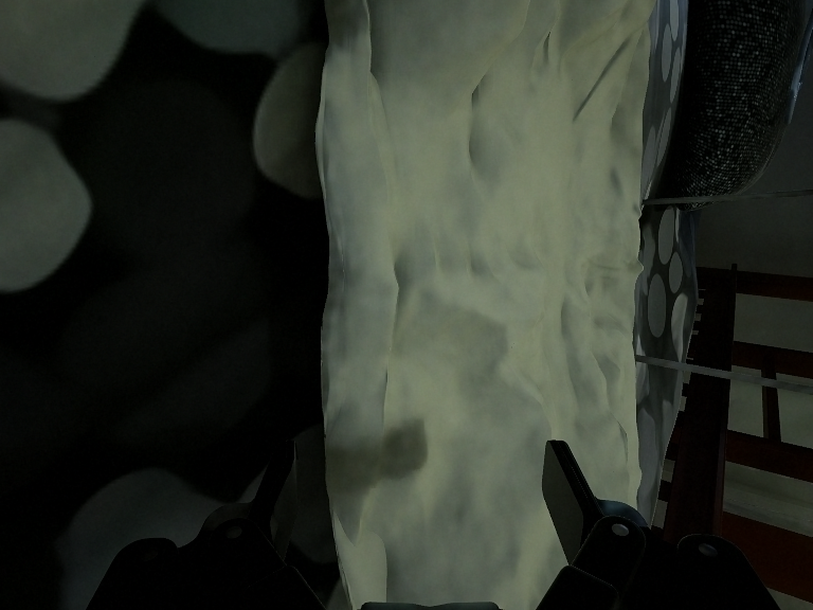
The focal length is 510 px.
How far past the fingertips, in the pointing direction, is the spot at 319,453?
Roughly 2.0cm.

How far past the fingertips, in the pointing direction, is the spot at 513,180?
Roughly 4.1cm.

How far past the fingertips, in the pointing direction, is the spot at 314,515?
Roughly 2.7cm.

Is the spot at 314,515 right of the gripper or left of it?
left

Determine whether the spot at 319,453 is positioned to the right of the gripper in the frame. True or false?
False

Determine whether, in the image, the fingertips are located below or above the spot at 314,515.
Above.

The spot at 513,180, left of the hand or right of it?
Right.

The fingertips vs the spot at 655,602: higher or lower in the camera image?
Higher.

